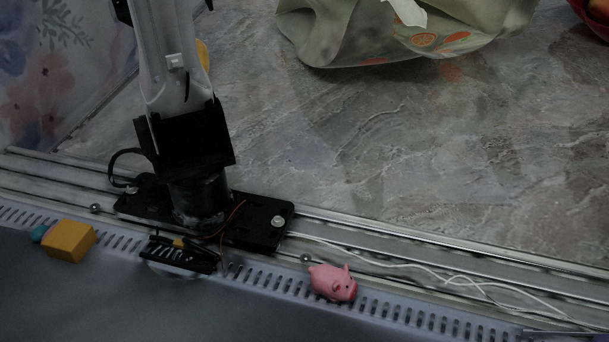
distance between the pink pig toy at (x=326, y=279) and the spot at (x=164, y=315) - 16.0 centimeters
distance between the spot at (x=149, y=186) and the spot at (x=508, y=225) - 41.2 centimeters
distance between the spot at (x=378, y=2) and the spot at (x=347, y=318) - 37.9 centimeters
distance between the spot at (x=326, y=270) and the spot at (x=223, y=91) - 38.9 centimeters
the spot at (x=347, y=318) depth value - 50.9 centimeters
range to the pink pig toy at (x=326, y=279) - 51.3 centimeters
